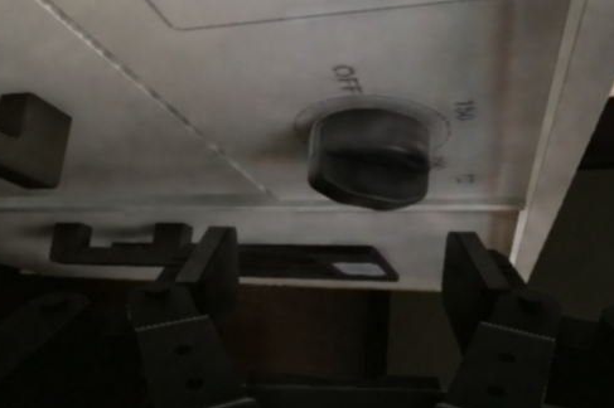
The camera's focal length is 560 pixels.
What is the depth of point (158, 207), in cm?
29.4
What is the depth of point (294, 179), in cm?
24.3
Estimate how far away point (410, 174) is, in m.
0.184
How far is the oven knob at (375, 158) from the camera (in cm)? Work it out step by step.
True size ~ 3.9 cm
Endpoints: (309, 152), (431, 164)
Size in pixels = sqrt((431 - 309)**2 + (164 - 152)**2) = 123 px
Distance = focal length * true size / size in pixels = 560 * 3.9 / 123 = 17.8 cm
